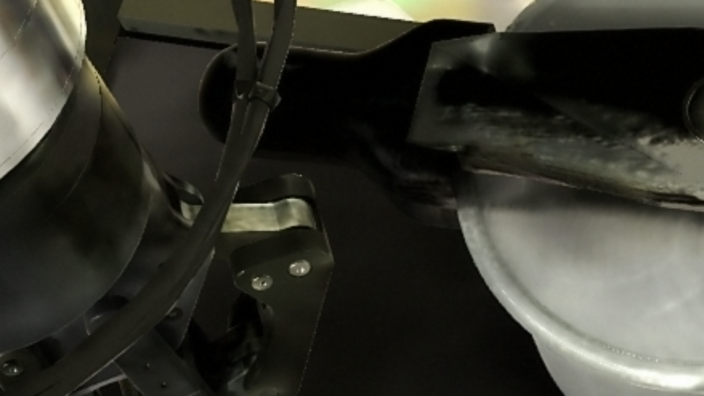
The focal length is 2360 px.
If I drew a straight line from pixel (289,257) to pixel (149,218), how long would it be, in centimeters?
3.7 cm

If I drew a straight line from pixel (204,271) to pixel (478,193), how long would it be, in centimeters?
7.8 cm

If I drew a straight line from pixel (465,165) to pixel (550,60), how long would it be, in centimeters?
3.5 cm

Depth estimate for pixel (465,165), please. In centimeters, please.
60.1 cm

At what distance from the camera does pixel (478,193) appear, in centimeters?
60.0 cm

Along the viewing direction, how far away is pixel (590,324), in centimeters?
57.5 cm

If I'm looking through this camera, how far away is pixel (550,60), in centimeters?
59.2 cm

